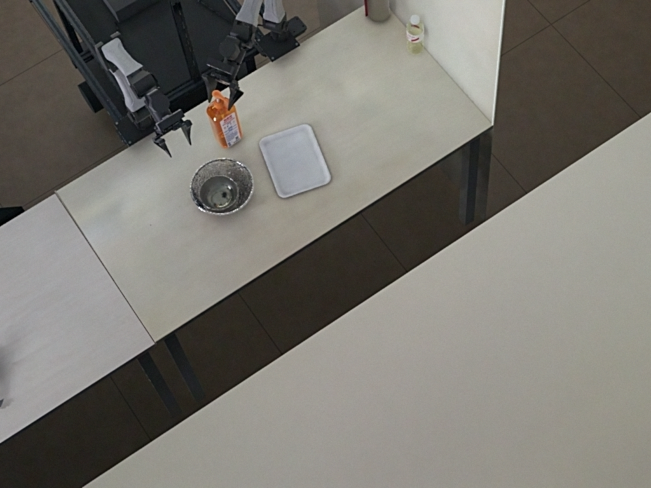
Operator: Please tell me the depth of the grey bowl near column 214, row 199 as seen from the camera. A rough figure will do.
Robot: 4.2 metres
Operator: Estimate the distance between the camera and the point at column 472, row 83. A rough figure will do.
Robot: 4.3 metres
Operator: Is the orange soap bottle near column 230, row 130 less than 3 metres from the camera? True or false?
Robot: false
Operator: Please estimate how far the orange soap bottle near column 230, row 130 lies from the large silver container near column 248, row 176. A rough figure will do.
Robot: 0.2 metres
